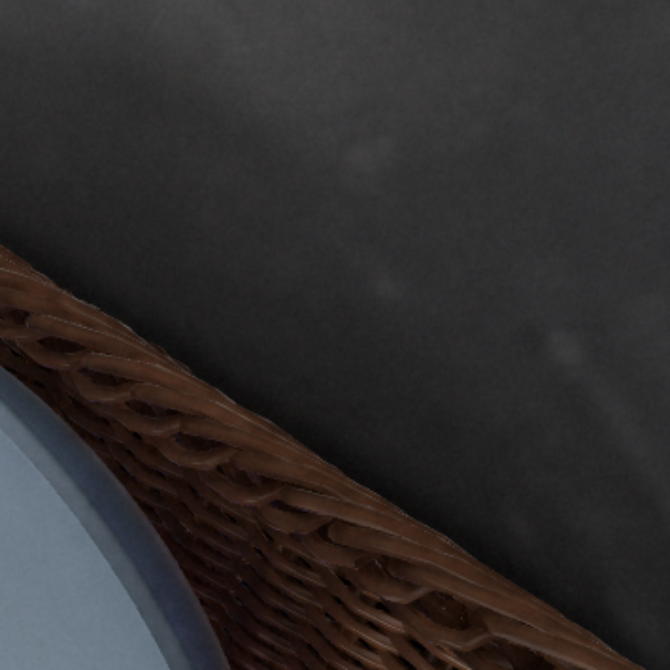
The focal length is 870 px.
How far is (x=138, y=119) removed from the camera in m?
0.21

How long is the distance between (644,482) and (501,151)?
0.07 metres

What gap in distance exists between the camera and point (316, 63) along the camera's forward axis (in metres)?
0.19

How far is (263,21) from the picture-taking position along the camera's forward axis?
193 millimetres

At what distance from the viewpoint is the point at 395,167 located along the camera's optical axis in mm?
187

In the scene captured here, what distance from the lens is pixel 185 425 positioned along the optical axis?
0.14 m

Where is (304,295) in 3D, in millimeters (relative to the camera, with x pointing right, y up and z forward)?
(-7, 9, 202)

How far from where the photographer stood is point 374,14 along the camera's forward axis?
0.18 m

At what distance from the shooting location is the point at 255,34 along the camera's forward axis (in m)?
0.20

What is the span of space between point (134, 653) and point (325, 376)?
77 mm

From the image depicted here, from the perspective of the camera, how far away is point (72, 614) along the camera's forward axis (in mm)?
157

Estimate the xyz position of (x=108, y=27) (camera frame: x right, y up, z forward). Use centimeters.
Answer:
(-5.4, 7.4, 21.0)

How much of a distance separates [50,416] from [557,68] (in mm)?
114

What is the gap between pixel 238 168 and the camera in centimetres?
20.3

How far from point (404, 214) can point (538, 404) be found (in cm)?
4.9

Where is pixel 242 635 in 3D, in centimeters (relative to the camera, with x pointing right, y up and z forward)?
(-2.2, -7.3, 20.7)

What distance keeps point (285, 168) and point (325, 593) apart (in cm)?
9.7
